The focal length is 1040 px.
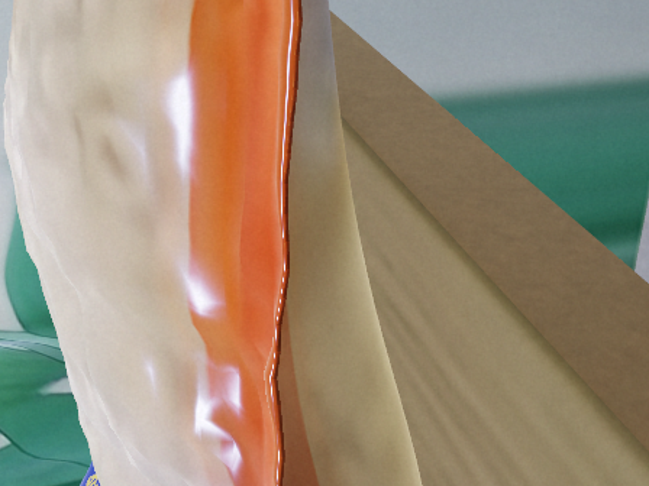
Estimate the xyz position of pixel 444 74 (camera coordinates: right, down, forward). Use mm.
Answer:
(99, -140, 865)

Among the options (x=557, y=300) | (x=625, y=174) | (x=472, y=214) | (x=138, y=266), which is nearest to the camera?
(x=138, y=266)

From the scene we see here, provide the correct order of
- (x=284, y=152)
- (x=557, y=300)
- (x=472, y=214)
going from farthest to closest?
(x=472, y=214)
(x=557, y=300)
(x=284, y=152)

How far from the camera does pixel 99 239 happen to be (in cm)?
10.5

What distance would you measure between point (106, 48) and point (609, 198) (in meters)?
0.932

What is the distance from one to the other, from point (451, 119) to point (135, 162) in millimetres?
117

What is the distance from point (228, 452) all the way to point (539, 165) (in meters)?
0.868

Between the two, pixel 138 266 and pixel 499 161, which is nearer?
pixel 138 266

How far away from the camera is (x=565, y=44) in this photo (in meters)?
0.888

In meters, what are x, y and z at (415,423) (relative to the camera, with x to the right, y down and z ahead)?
(0.016, 0.032, 0.182)

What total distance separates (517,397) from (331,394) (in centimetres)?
3.8

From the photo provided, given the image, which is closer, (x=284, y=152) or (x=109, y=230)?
(x=284, y=152)

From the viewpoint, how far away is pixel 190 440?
10.2cm

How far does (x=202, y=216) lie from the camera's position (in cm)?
9.2

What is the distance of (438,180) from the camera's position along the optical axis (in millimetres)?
180

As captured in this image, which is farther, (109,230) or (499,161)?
(499,161)

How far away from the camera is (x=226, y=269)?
0.298 feet

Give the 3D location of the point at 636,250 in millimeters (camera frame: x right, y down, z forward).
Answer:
(309, 8, 1026)

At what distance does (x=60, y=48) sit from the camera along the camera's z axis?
0.105 metres

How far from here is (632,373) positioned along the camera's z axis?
13.0 cm

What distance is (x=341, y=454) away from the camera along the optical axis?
0.377 feet

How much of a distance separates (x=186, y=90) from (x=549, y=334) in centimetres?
6.8

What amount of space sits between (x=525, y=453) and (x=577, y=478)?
0.014m
